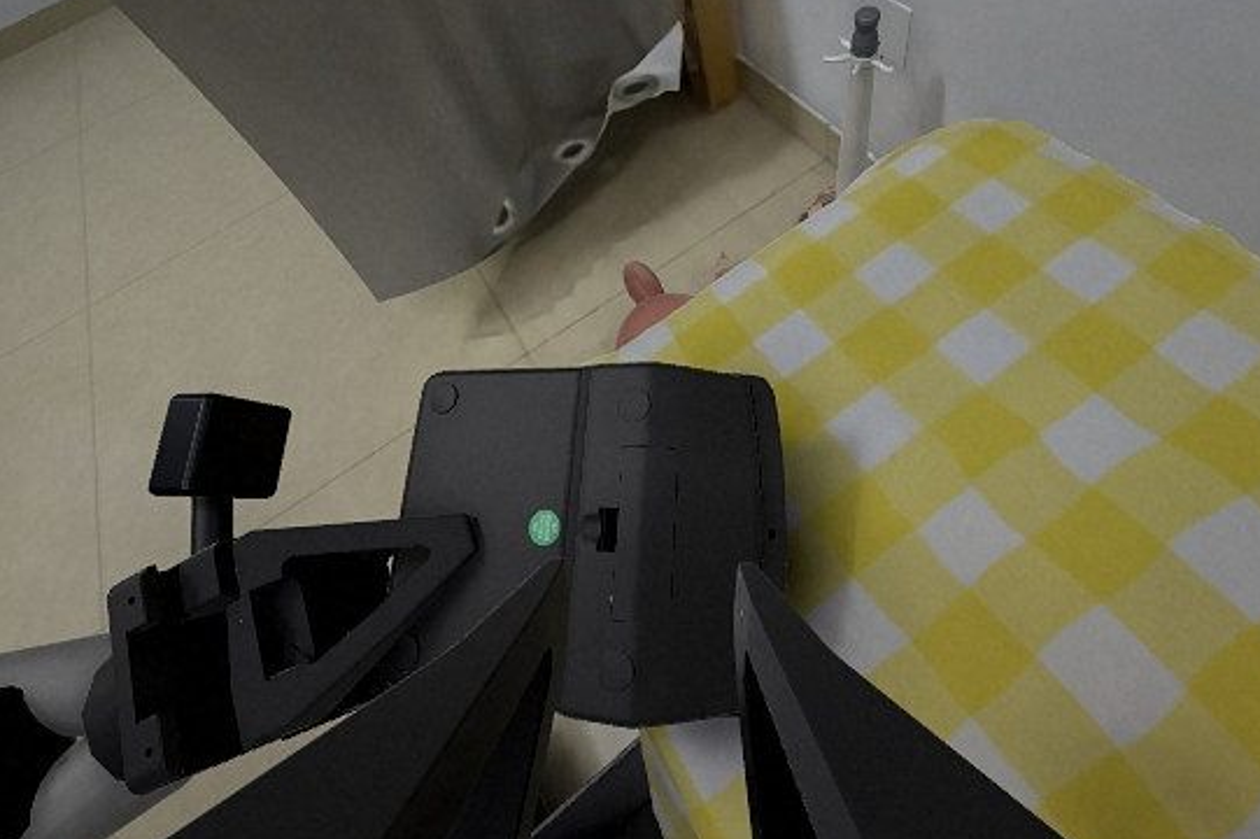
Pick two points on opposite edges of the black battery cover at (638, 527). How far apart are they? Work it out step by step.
True size ≈ 5.4 cm
Endpoints: (634, 622), (642, 447)
Size in pixels = √((642 - 634)² + (622 - 447)²) = 175 px
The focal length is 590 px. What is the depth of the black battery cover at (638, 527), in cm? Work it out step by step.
Distance = focal length · true size / size in pixels = 590 · 5.4 / 175 = 18.2 cm
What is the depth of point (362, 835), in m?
0.044
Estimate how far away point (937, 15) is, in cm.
74.1
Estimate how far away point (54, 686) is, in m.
0.216
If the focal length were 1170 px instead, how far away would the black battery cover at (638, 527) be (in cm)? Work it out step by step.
Distance = focal length · true size / size in pixels = 1170 · 5.4 / 175 = 36.1 cm
